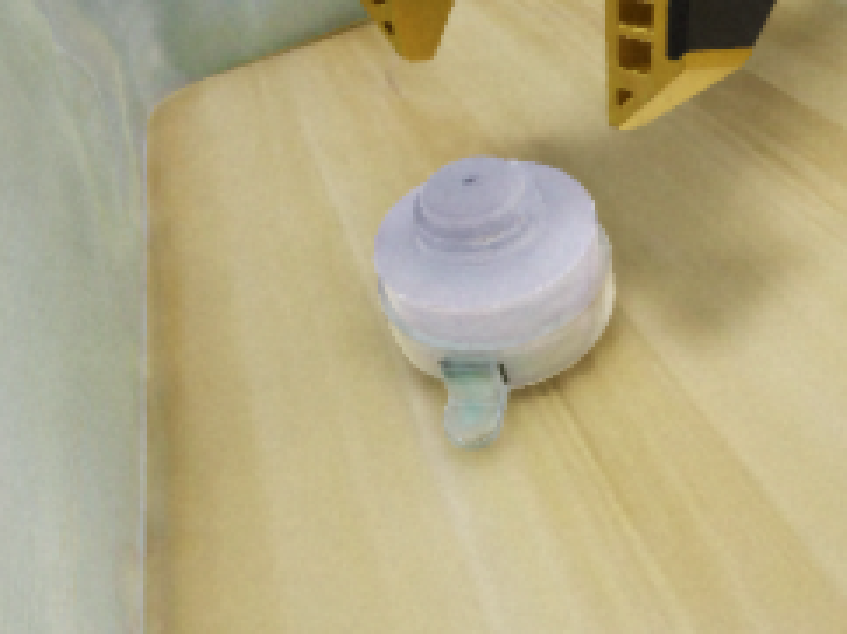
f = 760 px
A gripper closing on the round lid located at (x=495, y=281) needs an opening of about 8.5 cm.
